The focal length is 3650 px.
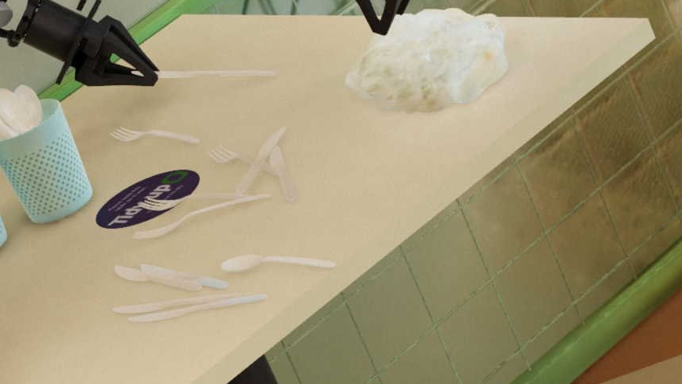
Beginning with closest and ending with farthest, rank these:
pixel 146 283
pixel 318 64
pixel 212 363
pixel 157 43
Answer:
pixel 212 363 < pixel 146 283 < pixel 318 64 < pixel 157 43

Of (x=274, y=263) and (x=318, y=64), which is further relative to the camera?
(x=318, y=64)

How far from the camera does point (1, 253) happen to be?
394.8 centimetres

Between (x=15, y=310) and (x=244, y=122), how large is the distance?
0.381 m

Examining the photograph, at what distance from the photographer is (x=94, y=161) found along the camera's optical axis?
4091mm

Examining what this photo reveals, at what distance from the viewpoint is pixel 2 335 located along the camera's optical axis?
3.738m

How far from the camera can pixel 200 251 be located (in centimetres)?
373.3

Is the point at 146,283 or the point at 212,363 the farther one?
the point at 146,283

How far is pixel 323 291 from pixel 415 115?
0.347 meters

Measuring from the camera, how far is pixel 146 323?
3621 millimetres

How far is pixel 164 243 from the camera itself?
379.1 cm

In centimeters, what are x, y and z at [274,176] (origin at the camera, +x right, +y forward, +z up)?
(-6.9, 383.7, 1.6)

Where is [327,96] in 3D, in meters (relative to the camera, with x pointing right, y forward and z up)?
(-0.015, 3.985, 0.104)

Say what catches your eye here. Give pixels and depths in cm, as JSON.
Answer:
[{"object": "white fork", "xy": [174, 202], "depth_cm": 387.6}, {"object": "white knife", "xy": [169, 73], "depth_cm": 412.4}, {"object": "blue cup", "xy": [51, 167], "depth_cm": 394.3}, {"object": "white plastic bag", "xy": [435, 57], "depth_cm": 382.4}]

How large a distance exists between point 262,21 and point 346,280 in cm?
78.1

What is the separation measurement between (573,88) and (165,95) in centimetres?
61.9

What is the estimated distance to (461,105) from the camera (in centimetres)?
380.8

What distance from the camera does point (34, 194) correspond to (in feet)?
12.978
